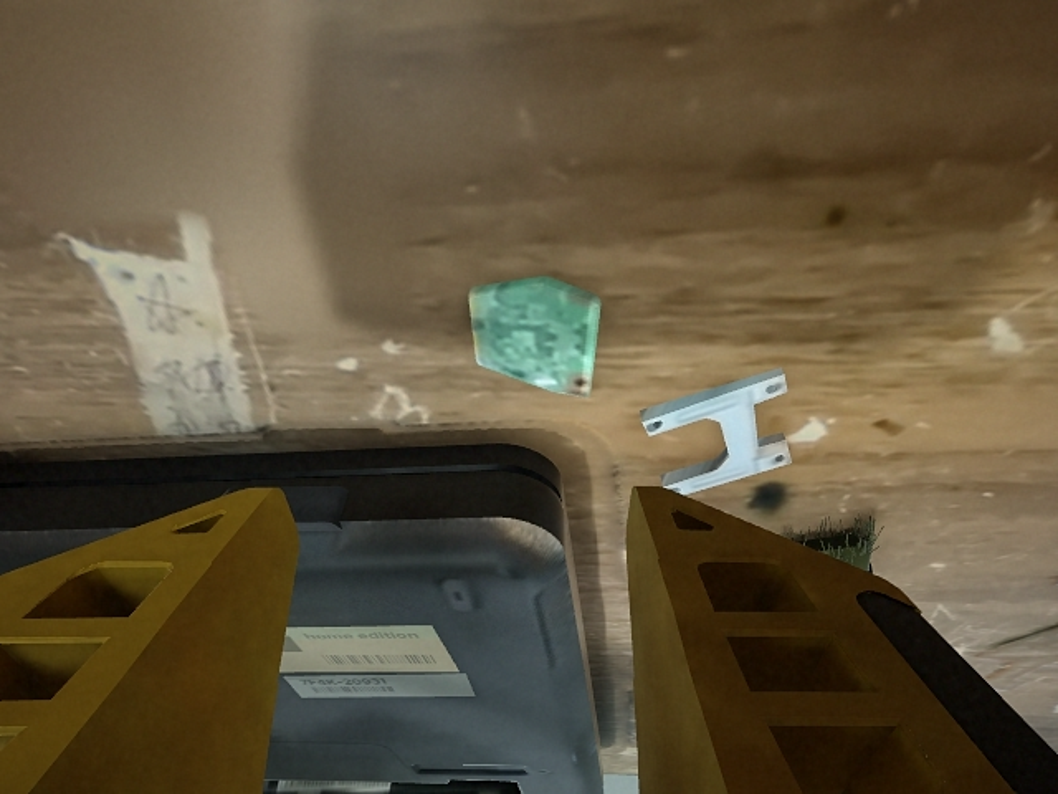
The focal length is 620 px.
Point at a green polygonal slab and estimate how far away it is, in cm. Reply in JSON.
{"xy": [521, 328], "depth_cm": 12.7}
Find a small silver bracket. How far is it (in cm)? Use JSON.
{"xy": [741, 459], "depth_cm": 15.3}
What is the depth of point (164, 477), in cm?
15.9
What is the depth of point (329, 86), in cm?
9.9
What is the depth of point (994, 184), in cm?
10.6
